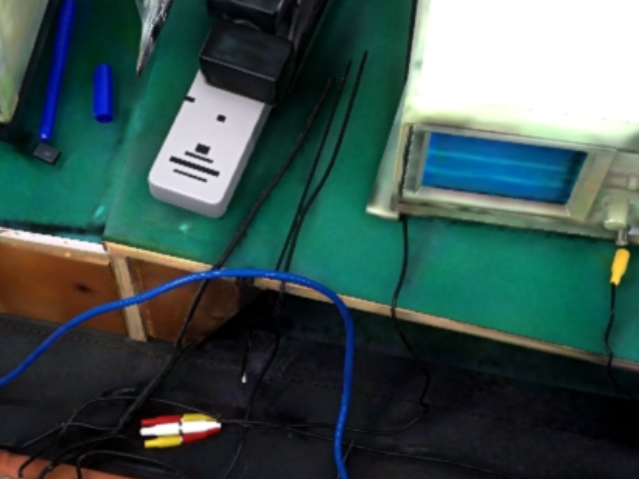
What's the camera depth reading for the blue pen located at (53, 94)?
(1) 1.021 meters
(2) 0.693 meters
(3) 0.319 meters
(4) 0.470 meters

1

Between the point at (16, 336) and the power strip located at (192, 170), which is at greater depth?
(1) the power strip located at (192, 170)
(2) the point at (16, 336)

2

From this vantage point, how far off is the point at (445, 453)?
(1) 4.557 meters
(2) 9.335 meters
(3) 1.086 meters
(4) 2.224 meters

3

